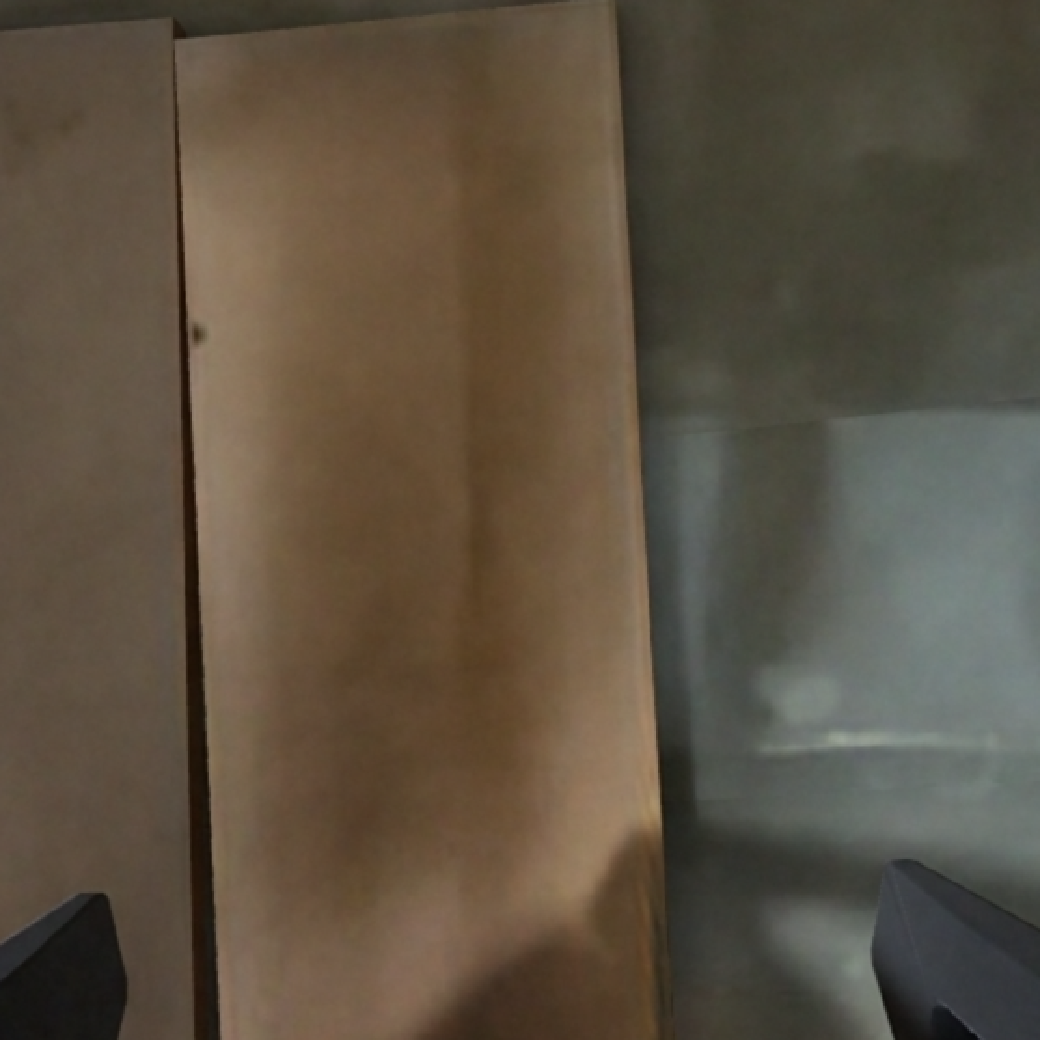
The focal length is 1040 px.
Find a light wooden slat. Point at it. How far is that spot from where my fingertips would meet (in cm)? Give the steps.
Where the fingertips would meet: at (503, 921), depth ≈ 11.1 cm
Light wooden slat: at (397, 491), depth ≈ 15.9 cm
Forward = object depth - fingertip depth = 15.9 - 11.1 = 4.8 cm
Right of the fingertips ≈ -1.8 cm
Down from the fingertips ≈ -5.0 cm
Total distance = sqrt(forward^2 + right^2 + down^2) = sqrt(4.8^2 + (-1.8)^2 + (-5.0)^2) = 7.2 cm
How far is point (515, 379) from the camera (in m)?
0.16
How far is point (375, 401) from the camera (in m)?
0.16
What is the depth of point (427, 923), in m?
0.16
